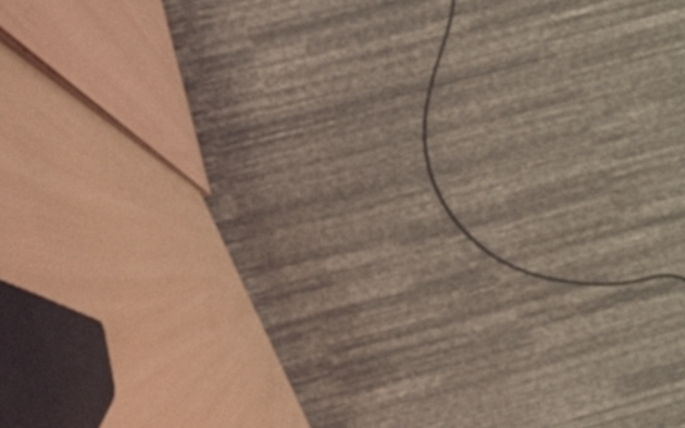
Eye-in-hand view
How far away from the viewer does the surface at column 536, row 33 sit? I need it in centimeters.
95.4
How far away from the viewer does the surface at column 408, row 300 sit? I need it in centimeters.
89.6
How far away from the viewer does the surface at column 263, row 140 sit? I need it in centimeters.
91.4
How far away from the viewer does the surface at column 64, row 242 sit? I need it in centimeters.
27.0
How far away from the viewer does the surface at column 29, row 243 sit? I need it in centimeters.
23.3
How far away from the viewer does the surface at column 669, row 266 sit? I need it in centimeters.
92.0
